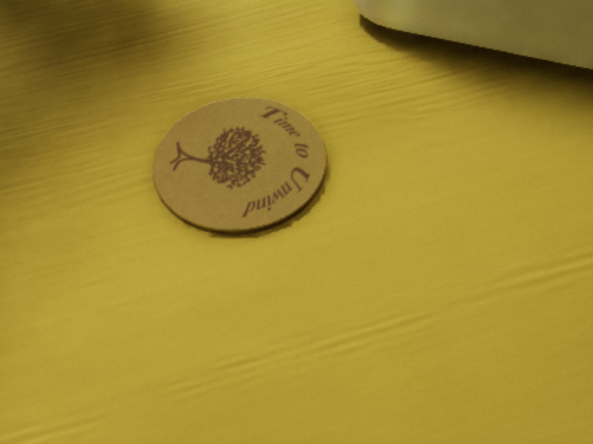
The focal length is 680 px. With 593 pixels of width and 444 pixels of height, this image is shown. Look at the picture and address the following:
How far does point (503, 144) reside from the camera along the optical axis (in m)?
0.39

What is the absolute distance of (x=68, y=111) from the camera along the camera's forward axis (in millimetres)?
415

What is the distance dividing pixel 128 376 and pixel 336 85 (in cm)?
21.3

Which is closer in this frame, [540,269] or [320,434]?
[320,434]

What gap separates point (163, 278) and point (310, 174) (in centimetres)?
9.7

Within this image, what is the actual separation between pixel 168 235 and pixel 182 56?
0.457ft

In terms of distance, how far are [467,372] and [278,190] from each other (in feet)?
0.44

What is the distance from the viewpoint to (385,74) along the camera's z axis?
0.42 meters

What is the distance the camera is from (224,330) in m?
0.33

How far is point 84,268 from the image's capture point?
35.0cm

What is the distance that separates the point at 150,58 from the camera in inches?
17.32

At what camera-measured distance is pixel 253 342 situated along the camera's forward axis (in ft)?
1.06

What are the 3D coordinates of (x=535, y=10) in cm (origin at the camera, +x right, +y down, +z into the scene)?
(13.5, -11.9, 38.3)

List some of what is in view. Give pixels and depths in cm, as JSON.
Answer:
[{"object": "brown coaster", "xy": [224, 154], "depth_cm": 38.4}]

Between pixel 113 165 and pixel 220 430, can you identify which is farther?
pixel 113 165

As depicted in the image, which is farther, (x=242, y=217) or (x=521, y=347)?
(x=242, y=217)

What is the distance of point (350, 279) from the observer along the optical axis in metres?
0.34

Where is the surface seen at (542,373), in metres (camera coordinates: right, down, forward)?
(0.111, 0.069, 0.307)
